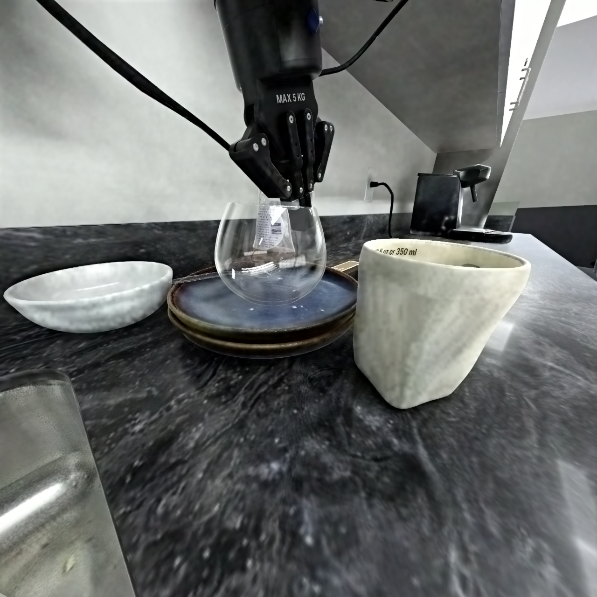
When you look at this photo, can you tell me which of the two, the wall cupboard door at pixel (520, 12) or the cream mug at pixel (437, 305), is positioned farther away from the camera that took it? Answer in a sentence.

The farther one is the wall cupboard door.

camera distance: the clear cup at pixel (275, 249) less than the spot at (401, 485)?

nope

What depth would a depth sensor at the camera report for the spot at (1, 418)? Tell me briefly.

Looks like 181 mm.

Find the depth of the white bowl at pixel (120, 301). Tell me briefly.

208 mm from the camera.

